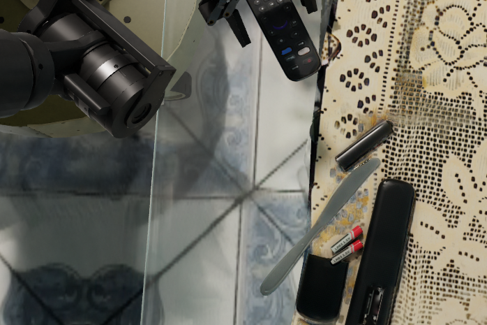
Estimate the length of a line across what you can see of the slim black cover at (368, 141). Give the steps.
Real span ≈ 8.2 cm
Edge pixels: (339, 164), (392, 123)
Span in the image = sqrt((392 - 339)^2 + (164 - 123)^2) = 67 px
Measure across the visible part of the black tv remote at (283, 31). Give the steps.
Real span ≈ 5.0 cm
Edge pixels: (266, 40), (302, 22)
Span in the image = sqrt((302 - 266)^2 + (40 - 22)^2) = 40 px
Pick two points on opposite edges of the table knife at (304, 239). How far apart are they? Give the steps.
Real span ≈ 20.9 cm
Edge pixels: (260, 292), (373, 158)
Span in the image = sqrt((373 - 260)^2 + (292 - 158)^2) = 175 px
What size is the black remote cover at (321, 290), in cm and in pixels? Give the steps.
Real span ≈ 7.5 cm
Edge pixels: (315, 321), (329, 258)
Span in the image = sqrt((329 - 315)^2 + (321 - 258)^2) = 65 px
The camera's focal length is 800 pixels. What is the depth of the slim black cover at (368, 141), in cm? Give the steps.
Depth = focal length * real span / span in the image = 800 * 8.2 / 67 = 97.9 cm
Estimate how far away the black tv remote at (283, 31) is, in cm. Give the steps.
Depth = focal length * real span / span in the image = 800 * 5.0 / 40 = 100.0 cm
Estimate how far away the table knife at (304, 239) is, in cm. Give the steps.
Depth = focal length * real span / span in the image = 800 * 20.9 / 175 = 95.5 cm
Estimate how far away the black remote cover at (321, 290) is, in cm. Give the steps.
Depth = focal length * real span / span in the image = 800 * 7.5 / 65 = 92.3 cm
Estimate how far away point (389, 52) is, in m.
1.00
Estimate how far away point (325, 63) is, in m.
0.99
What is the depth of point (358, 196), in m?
0.97
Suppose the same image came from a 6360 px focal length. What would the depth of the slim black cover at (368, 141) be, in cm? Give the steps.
Depth = focal length * real span / span in the image = 6360 * 8.2 / 67 = 778.4 cm
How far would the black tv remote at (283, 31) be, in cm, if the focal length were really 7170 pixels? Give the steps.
Depth = focal length * real span / span in the image = 7170 * 5.0 / 40 = 896.2 cm
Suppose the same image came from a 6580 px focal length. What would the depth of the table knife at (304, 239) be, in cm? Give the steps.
Depth = focal length * real span / span in the image = 6580 * 20.9 / 175 = 785.8 cm
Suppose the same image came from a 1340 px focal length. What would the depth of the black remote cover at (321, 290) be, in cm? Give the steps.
Depth = focal length * real span / span in the image = 1340 * 7.5 / 65 = 154.6 cm
